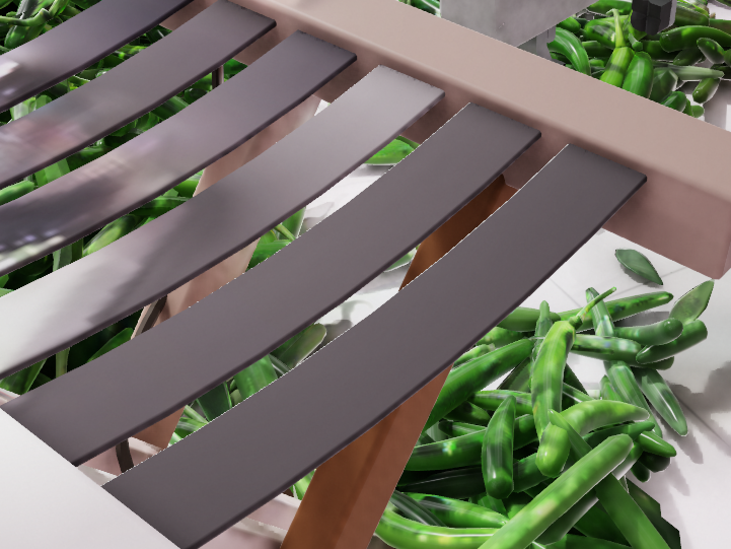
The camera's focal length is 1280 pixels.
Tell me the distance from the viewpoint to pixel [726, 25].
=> About 122.7 centimeters.
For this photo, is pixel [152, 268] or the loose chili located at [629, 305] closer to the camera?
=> It looks like pixel [152, 268] is nearer.
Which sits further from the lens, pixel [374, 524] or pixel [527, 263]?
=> It would be pixel [374, 524].
